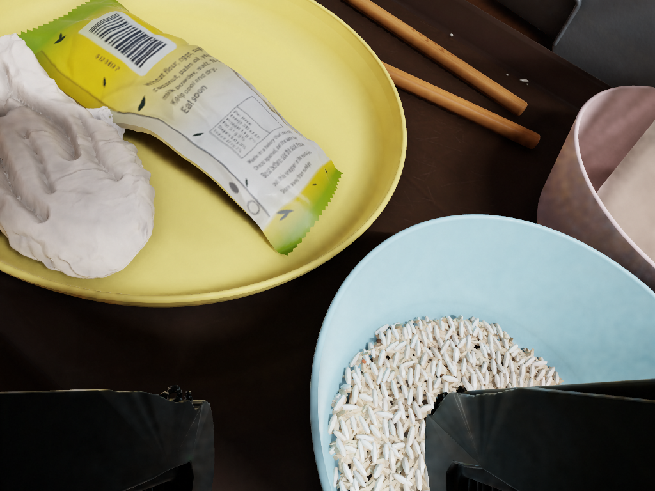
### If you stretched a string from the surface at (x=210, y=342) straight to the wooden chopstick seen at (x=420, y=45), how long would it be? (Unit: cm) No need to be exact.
Around 20cm.

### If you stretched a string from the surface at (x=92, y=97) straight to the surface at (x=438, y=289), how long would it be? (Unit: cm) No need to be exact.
Around 15cm.

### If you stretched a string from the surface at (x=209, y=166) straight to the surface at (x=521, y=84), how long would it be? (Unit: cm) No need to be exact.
Around 20cm.

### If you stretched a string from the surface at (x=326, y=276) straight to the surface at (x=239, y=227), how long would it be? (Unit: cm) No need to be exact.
Around 4cm.

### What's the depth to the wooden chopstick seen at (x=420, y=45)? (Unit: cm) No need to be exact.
27cm from the camera.

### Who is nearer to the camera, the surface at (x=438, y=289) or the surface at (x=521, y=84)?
The surface at (x=438, y=289) is nearer the lens.

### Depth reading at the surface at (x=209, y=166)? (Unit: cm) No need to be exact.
18cm, roughly.

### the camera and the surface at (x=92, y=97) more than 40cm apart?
No

